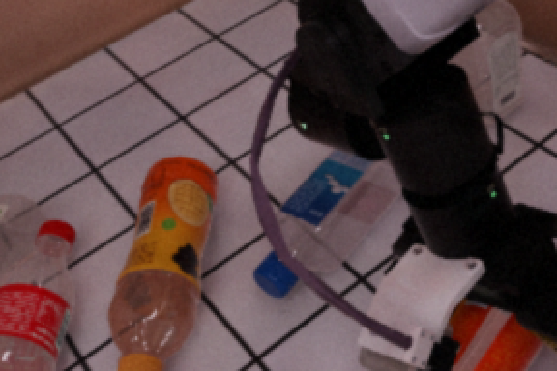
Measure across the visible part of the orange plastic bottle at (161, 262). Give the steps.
Physical size: about 5.7 cm
Edges: (127, 254), (200, 272)
Size in pixels = sqrt((200 - 127)^2 + (272 - 254)^2) = 75 px
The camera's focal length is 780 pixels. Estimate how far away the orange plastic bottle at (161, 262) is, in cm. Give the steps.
Distance = focal length * physical size / size in pixels = 780 * 5.7 / 75 = 59.3 cm
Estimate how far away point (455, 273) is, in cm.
44.1
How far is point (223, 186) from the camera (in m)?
0.72
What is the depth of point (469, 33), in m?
0.41
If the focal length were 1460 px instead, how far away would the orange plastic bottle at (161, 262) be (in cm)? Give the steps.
Distance = focal length * physical size / size in pixels = 1460 * 5.7 / 75 = 111.0 cm
